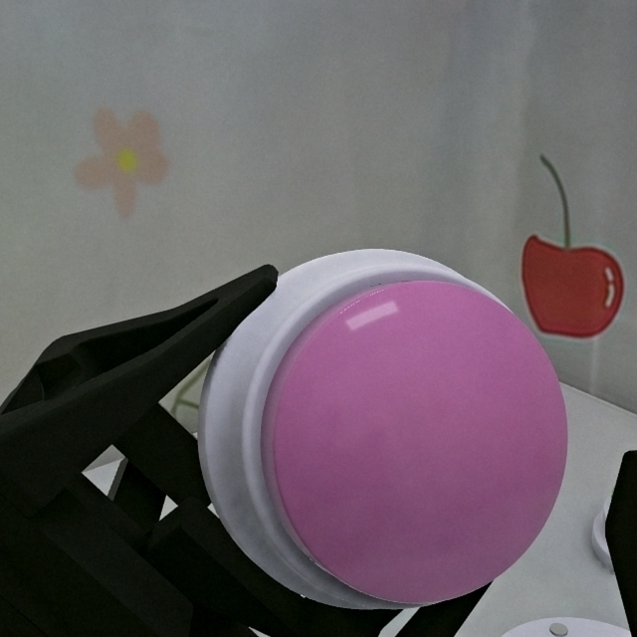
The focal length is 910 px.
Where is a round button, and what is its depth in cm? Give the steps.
Pixel: (341, 378)
Endpoints: (245, 318), (521, 556)
Apparent span = √((521 - 245)² + (556 - 318)²) = 364 px
True span ≈ 8.0 cm
Depth = focal length · true span / apparent span = 910 · 8.0 / 364 = 20.0 cm
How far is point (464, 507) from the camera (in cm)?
19.0
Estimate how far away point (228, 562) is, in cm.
26.8
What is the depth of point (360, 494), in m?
0.186
